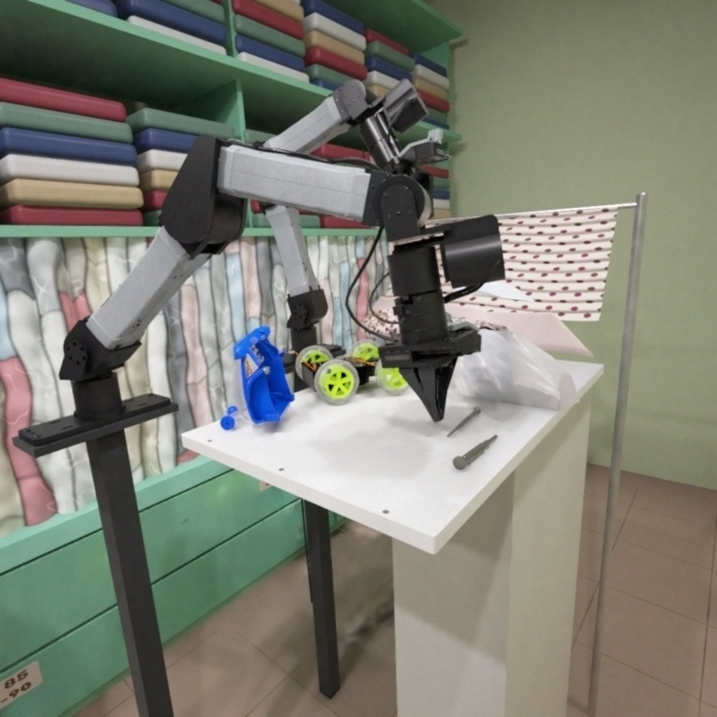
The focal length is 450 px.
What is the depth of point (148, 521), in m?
1.327
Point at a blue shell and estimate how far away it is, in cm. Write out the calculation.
Position in the image: (268, 384)
Endpoints: (244, 338), (260, 424)
Span in the image = sqrt((260 - 244)^2 + (424 - 338)^2) = 87 px
Real span ≈ 11.6 cm
Distance = focal length * real span / span in the image = 450 * 11.6 / 87 = 60.0 cm
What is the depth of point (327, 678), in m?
1.236
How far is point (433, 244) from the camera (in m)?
0.489
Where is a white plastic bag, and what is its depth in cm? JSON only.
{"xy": [512, 377], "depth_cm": 67.0}
